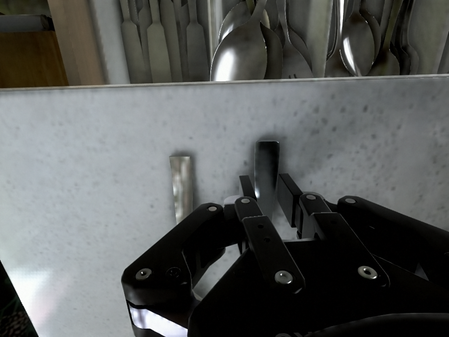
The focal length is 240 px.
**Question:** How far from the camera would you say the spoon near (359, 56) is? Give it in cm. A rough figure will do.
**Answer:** Around 28 cm

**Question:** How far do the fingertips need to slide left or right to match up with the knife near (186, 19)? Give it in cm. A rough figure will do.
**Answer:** 7 cm to the left

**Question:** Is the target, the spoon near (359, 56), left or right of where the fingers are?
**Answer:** Right

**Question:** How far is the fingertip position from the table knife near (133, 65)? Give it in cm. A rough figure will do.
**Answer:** Around 23 cm

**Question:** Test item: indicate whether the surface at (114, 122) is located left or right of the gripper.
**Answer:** Left

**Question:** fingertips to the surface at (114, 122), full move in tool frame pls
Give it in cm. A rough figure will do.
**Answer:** 11 cm to the left; 5 cm up; 1 cm forward

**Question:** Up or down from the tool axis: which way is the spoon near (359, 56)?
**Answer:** Up

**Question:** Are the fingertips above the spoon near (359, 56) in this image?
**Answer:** No

